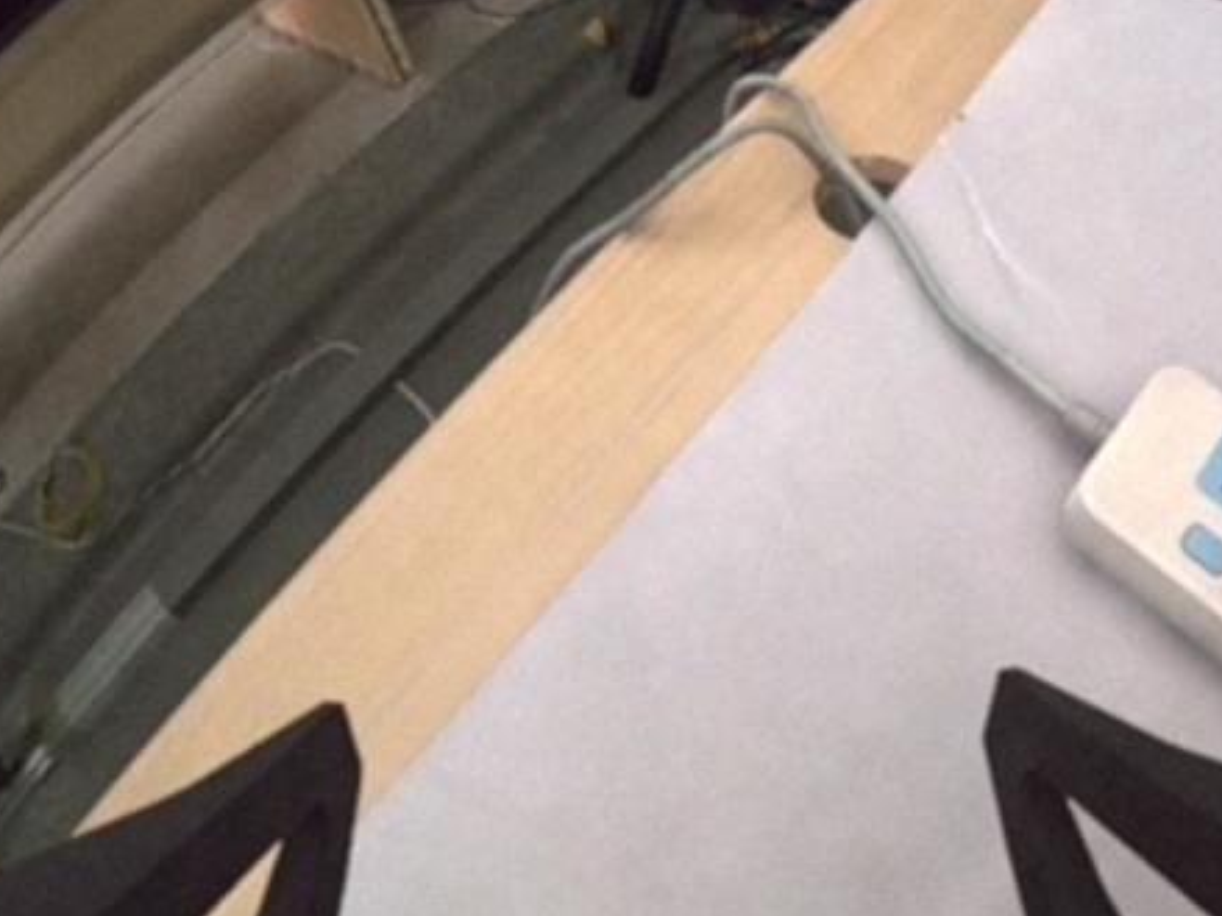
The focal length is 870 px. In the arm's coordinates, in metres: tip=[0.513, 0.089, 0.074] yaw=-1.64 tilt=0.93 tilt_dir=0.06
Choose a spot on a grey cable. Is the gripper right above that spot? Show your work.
Grey cable: at (569, 257)
Spot straight below the gripper: (759, 801)
Error right in the picture ≈ -0.081 m
Error up in the picture ≈ 0.262 m
Picture right, in the arm's axes = (cos(yaw), sin(yaw)) = (cos(-1.64), sin(-1.64)) = (-0.069, -0.998)
Picture up, in the arm's axes = (-sin(yaw), cos(yaw)) = (0.998, -0.069)
Move = error right × picture right + error up × picture up = -0.081 × (-0.069, -0.998) + 0.262 × (0.998, -0.069) = (0.267, 0.063) m
Goal = tip + move = (0.513, 0.089) + (0.267, 0.063) = (0.780, 0.152) m
Distance to move = √(0.267² + 0.063²) = 0.274 m
Lined up (within 0.02 m)? 0.274 ≥ 0.02, so no
